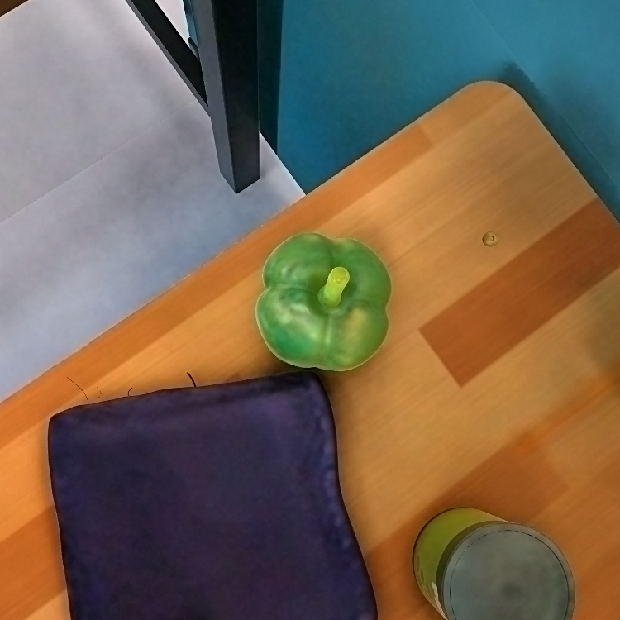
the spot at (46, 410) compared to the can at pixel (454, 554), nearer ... the can at pixel (454, 554)
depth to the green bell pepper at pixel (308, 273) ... 0.24 meters
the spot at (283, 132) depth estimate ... 0.74 meters
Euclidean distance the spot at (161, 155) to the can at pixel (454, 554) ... 0.71 meters
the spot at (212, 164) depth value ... 0.86 meters
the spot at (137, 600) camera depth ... 0.27 meters
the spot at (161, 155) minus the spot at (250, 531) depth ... 0.58 meters
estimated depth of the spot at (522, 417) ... 0.30 meters
